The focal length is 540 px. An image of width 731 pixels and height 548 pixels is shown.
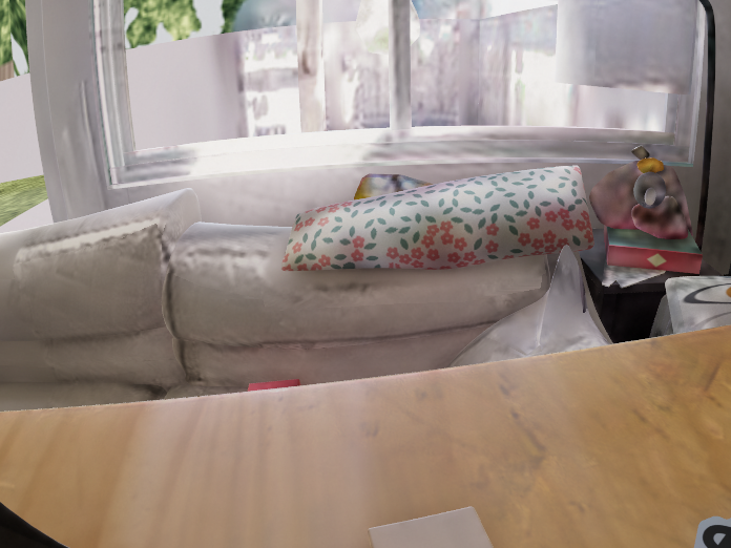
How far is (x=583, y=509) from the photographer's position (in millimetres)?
139

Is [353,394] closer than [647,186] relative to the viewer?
Yes

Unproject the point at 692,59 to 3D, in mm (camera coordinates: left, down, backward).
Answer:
(-750, -530, -1050)

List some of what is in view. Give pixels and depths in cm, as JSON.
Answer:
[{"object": "arc lamp", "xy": [598, 51], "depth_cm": 105.9}, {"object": "flowered pillow", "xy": [512, 206], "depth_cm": 115.4}]

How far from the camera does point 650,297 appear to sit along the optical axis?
123.1cm

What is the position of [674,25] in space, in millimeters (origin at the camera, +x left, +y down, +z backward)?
(-658, -571, -978)

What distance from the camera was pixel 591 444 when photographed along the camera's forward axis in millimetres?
164

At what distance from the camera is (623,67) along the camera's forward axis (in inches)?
40.85

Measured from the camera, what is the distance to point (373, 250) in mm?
1195

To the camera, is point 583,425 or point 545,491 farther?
point 583,425

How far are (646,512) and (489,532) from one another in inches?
1.87

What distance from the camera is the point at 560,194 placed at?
1157 millimetres

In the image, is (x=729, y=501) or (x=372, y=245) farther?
(x=372, y=245)

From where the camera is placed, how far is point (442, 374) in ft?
0.70

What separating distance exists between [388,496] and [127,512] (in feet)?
0.28

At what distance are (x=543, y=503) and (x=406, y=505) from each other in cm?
4.1

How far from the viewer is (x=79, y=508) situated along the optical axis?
0.509ft

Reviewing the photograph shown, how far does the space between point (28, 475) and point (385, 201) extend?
1.12 m
